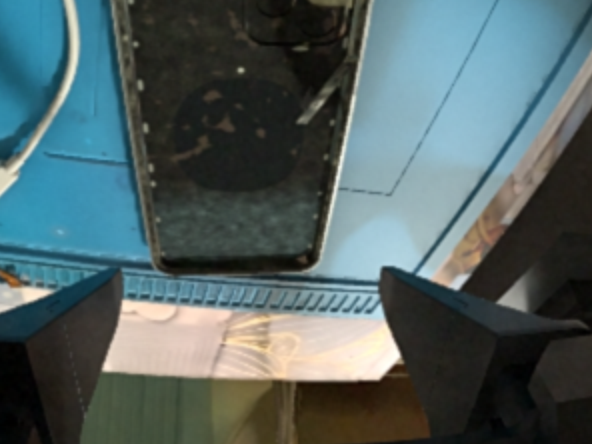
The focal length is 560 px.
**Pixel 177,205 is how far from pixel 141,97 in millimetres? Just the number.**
53

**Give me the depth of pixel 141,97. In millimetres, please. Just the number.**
169

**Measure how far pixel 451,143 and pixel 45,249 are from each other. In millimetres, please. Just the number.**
174

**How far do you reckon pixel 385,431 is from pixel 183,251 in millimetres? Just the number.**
1634

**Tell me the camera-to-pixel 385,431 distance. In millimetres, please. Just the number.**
1695

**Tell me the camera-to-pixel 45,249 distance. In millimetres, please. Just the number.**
227

